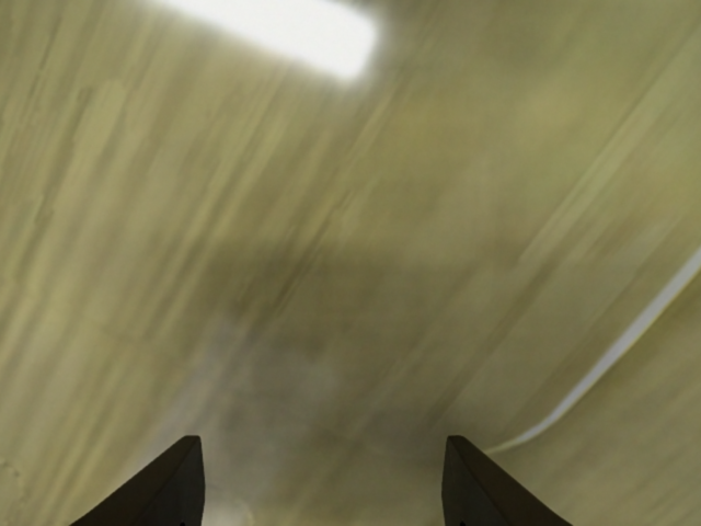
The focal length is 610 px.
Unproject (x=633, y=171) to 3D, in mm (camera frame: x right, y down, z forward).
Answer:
(54, -17, 116)

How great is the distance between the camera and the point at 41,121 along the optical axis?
11.0 cm

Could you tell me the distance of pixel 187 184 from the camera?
115 mm

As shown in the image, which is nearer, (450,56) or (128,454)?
(450,56)

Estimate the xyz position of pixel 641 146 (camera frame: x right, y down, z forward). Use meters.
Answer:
(0.055, -0.022, 0.114)

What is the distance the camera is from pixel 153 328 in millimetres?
128

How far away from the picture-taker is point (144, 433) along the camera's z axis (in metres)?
0.139

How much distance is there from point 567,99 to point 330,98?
0.043 m

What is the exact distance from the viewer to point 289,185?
0.116m

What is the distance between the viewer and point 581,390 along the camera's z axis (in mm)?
137

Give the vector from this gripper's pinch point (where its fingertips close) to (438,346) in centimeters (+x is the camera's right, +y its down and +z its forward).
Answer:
(2.4, -1.9, 1.9)

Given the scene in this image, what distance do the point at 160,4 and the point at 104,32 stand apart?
11 mm

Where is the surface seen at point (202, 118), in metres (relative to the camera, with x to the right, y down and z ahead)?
(-0.027, -0.026, 0.110)

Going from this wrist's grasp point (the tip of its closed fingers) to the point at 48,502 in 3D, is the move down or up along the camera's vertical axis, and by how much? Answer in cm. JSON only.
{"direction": "down", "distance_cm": 2.1}

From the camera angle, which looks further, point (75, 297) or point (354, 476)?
point (354, 476)

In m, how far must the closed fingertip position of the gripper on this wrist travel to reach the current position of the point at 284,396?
0.027

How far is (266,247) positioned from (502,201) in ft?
0.154

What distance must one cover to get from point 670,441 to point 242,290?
0.106 m

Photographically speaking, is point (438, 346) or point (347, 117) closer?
point (347, 117)

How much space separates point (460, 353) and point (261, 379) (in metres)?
0.044

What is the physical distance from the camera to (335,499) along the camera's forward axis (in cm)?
14.8

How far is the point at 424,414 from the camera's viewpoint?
0.455 feet

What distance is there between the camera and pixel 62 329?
0.128 m

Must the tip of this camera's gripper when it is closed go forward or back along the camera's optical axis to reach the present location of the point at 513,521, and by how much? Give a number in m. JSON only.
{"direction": "back", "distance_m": 0.036}

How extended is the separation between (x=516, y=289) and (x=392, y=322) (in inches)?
1.05
